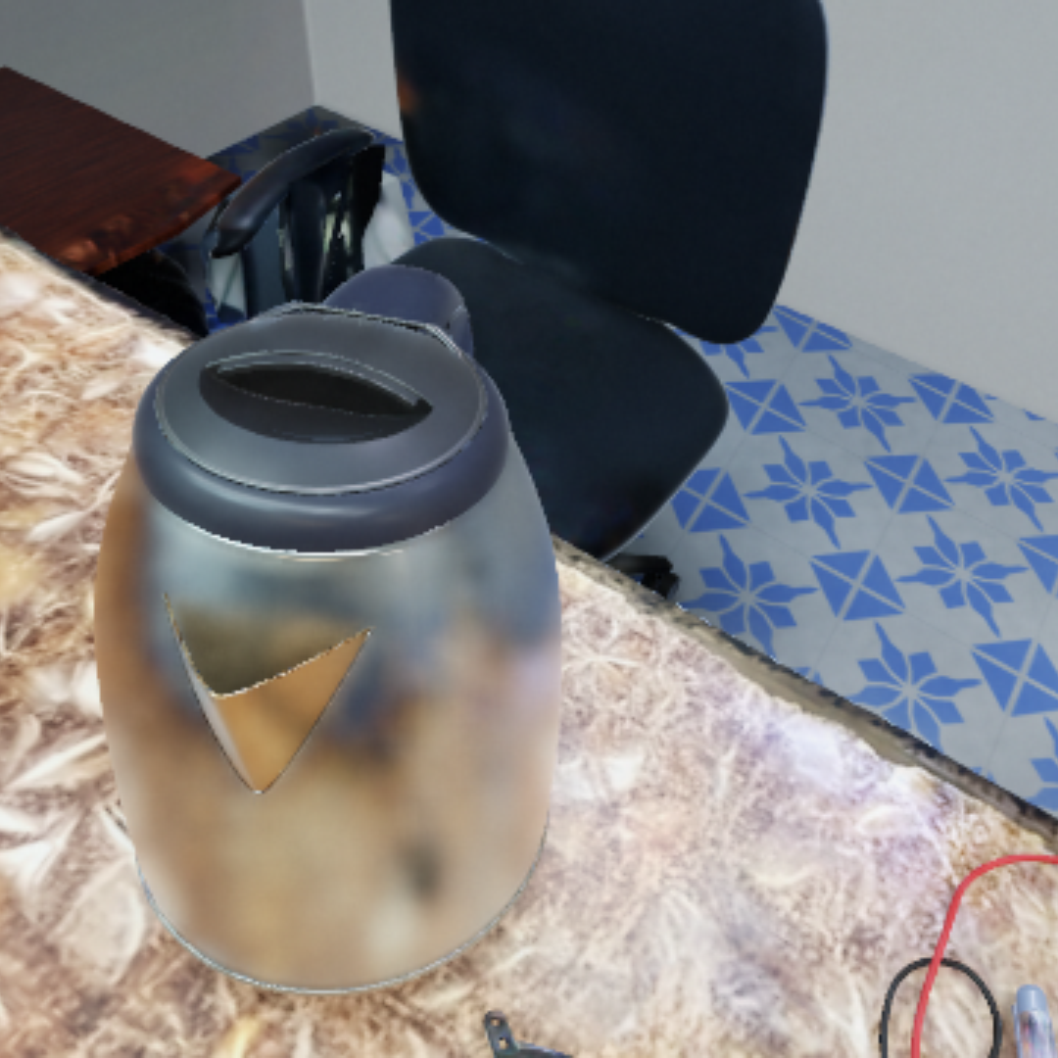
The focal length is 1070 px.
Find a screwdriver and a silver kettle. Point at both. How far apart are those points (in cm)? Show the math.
Screwdriver: pixel (1035, 1030), depth ≈ 37.8 cm
Silver kettle: pixel (239, 621), depth ≈ 26.6 cm
Offset in the image plane ≈ 28.6 cm
Depth offset = 37.8 − 26.6 = 11.2 cm
Total distance = √(offset in the image plane² + depth offset²) = √(28.6² + 11.2²) = 30.7 cm
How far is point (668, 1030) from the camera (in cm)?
37.8
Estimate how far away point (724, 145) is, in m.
1.192
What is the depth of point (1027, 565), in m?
1.935
